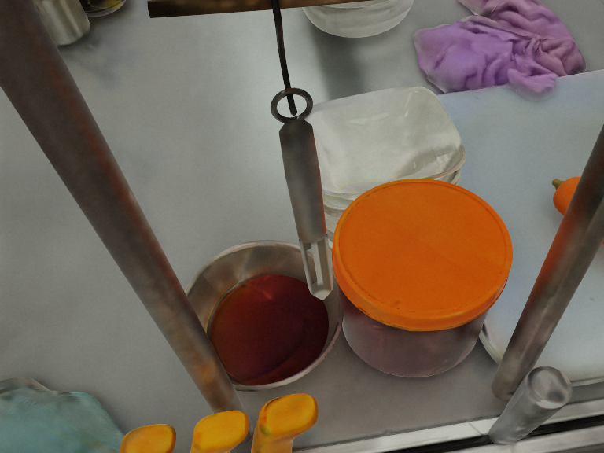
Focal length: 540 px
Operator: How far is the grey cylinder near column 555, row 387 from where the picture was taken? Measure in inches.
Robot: 15.5in
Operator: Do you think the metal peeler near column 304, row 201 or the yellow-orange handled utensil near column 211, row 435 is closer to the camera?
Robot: The metal peeler
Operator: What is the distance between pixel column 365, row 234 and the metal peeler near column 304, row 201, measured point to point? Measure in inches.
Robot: 7.6in
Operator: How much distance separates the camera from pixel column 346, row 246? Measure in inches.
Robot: 17.5in
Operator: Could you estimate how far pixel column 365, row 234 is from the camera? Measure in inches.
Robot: 17.7in
